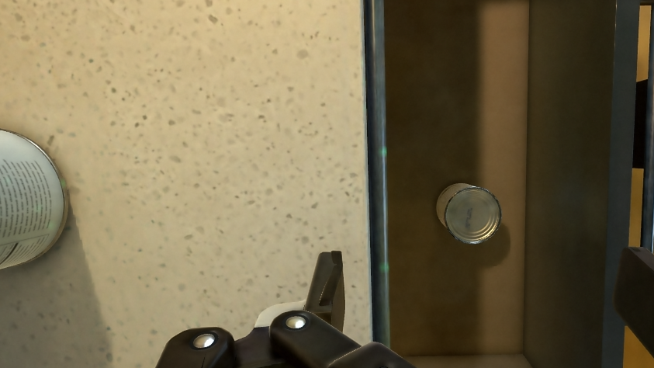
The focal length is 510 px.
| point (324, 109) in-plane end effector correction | Left: 6.1 cm / up: 2.8 cm. |
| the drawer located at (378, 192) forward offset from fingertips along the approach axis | 18.1 cm. |
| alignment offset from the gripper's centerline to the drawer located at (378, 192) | Left: 3.2 cm / down: 3.8 cm. |
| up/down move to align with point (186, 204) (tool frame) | Down: 2.1 cm. |
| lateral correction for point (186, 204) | Left. |
